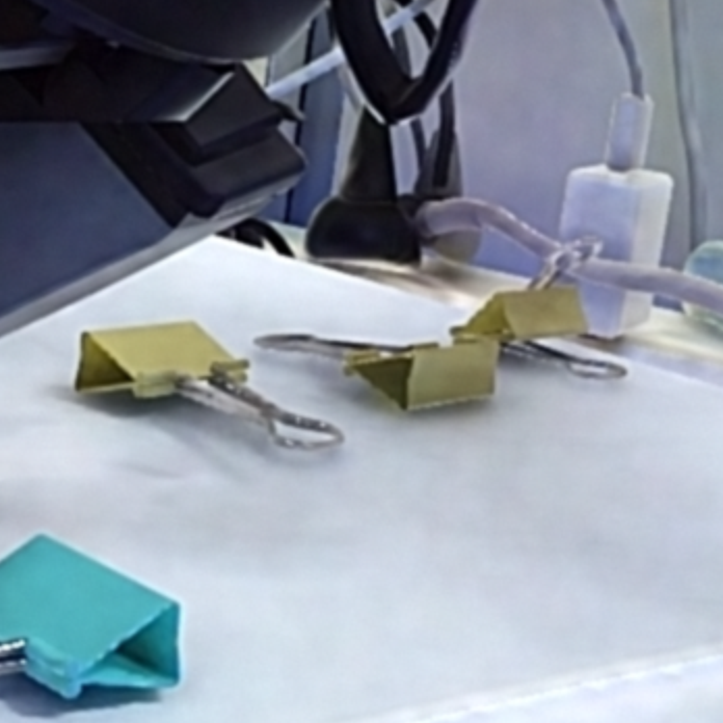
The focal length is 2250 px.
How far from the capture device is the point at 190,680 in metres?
0.259

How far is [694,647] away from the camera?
0.295m

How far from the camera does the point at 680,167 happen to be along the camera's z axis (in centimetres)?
77.4

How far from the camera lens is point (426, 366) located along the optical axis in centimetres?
39.4

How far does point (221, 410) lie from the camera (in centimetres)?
38.0

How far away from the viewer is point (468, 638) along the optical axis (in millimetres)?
286

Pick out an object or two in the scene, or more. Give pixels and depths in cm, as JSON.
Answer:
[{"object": "yellow binder clip", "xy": [449, 375], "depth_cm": 40.0}, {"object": "teal binder clip", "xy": [82, 616], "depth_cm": 25.0}]

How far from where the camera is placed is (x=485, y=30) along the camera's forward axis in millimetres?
827

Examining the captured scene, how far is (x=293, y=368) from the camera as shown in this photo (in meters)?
0.416

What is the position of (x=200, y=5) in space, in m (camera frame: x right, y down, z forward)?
(-0.016, -0.035, 0.221)

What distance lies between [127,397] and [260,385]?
3.0cm

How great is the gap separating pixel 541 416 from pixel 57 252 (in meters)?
0.145

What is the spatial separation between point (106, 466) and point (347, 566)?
4.9cm

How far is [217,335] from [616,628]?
6.15 inches

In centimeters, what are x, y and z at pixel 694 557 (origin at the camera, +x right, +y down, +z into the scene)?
(5.0, 2.9, 33.5)
